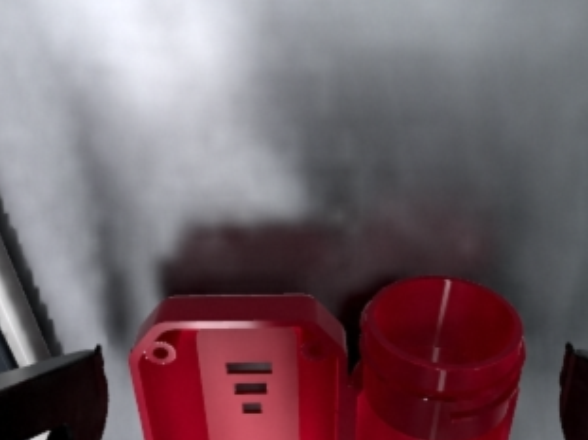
Q1. Say the depth of the spot at pixel column 445, row 320. A rough figure will do.
A1. Approx. 13 cm

Q2. Is the spot at pixel column 498, row 133 nearer the camera than the spot at pixel column 250, row 338 is? Write 1 for yes and 0 for no.
A2. 1

Q3. From the camera, how far is the spot at pixel column 278, row 335? A rough figure will do.
A3. Approx. 14 cm

